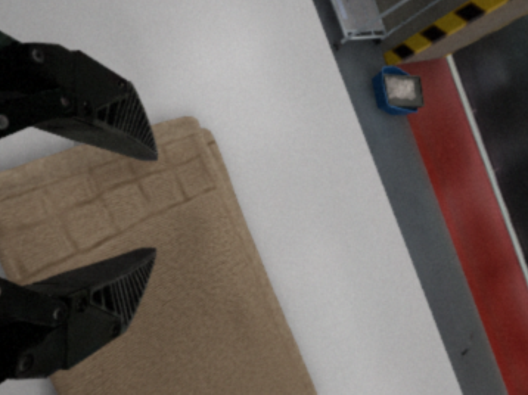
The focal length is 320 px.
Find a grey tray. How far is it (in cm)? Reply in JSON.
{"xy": [416, 78], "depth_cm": 184.9}
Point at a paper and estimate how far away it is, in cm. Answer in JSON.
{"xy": [406, 87], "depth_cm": 182.4}
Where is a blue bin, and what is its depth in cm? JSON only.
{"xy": [378, 92], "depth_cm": 179.2}
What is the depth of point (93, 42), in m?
0.26
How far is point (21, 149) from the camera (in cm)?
22.1
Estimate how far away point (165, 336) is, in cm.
24.0
